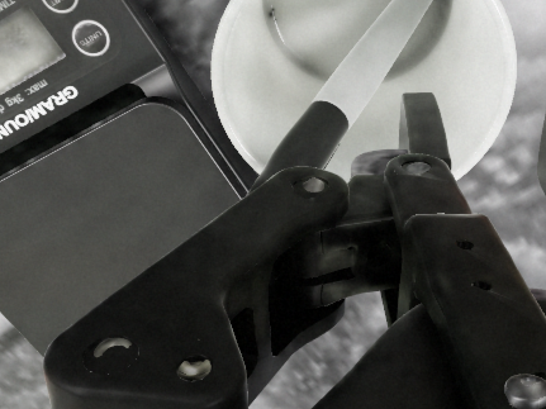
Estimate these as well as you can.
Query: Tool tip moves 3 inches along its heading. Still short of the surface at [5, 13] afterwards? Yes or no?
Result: Yes
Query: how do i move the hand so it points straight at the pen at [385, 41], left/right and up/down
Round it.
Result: 1 inch left and 0 inches up
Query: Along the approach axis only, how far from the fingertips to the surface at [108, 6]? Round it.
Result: About 4 inches
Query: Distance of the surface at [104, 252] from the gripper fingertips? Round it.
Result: About 8 inches
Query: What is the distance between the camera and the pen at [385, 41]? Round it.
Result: About 9 inches
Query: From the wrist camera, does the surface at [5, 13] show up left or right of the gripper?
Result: Left
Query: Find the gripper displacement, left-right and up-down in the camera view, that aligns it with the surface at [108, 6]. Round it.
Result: 5 inches left and 0 inches up
